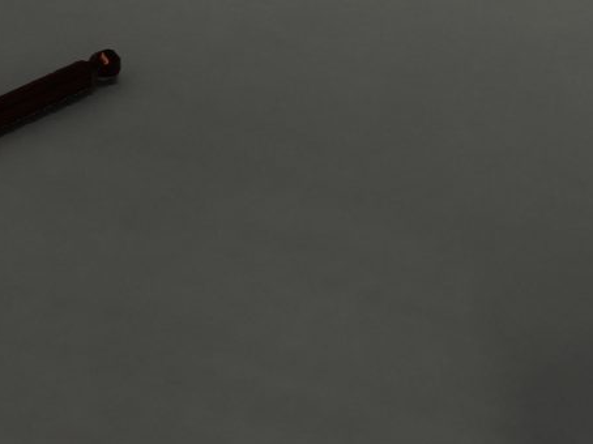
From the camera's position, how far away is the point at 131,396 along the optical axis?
44.0cm

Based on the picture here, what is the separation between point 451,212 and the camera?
49.7 cm

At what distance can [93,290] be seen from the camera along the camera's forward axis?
470mm

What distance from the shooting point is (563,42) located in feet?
1.84

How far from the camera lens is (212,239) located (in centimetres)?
48.6

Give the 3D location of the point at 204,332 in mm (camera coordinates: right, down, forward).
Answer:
(-16, 19, 458)

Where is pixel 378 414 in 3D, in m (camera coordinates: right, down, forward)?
(0.014, 0.032, 0.437)

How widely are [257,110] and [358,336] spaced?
0.09 metres

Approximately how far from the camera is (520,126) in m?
0.53

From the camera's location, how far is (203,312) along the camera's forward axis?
0.46 meters

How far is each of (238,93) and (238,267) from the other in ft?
0.23

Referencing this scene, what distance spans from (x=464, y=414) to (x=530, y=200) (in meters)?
0.07

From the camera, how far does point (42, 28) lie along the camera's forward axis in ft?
1.85

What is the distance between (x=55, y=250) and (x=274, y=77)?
0.08m

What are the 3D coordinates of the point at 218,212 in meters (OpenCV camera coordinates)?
(-0.015, -0.002, 0.495)

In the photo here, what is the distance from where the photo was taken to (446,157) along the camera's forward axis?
0.52 m
